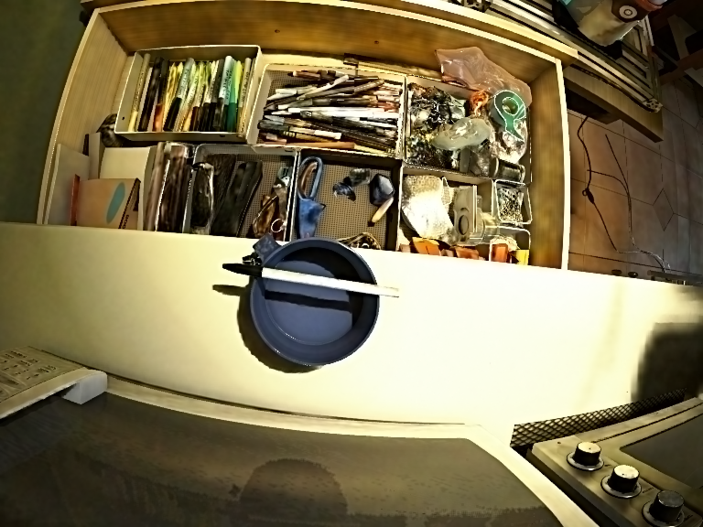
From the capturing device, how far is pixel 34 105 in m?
0.337

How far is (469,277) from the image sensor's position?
1.172 ft

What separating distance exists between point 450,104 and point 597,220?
1.344 meters

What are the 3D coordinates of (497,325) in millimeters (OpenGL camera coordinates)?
(160, -68, -363)

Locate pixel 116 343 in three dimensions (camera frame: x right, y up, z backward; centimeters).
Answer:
(-25.0, -8.5, -31.4)

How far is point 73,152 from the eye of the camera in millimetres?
389

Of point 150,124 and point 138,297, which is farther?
point 150,124

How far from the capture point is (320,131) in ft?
1.615

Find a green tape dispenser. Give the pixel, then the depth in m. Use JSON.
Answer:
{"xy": [500, 103], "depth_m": 0.485}

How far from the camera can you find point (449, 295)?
0.355 m

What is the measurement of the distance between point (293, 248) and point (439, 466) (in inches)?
8.64

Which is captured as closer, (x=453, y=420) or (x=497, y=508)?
(x=497, y=508)

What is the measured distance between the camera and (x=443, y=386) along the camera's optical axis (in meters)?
0.356

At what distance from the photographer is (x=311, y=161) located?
53.2 cm

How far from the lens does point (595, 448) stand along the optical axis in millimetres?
276

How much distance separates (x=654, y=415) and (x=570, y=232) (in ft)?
4.008

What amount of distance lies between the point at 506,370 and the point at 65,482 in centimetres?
41.5

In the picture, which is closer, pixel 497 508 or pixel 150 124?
pixel 497 508
